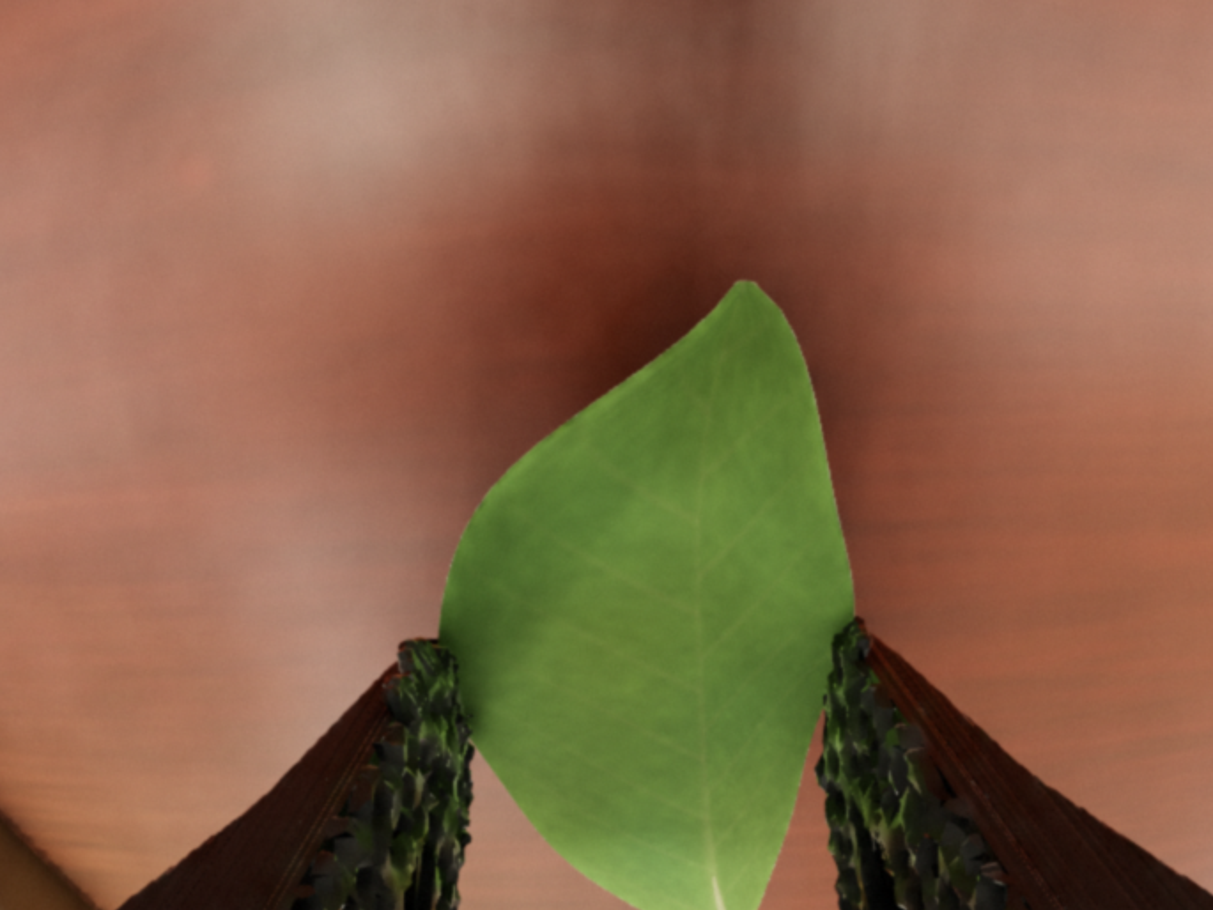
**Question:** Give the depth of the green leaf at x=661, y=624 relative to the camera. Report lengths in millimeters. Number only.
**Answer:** 96

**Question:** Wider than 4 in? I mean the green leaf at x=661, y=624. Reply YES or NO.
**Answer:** NO

